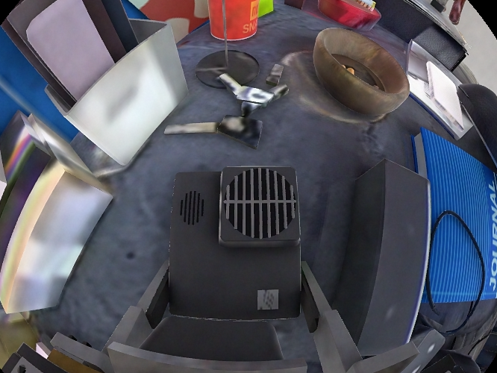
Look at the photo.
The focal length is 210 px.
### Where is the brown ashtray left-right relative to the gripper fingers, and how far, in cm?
Right 9.4 centimetres

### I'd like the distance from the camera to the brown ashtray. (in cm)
~14.9 centimetres

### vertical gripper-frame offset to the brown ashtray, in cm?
Up 12.9 centimetres

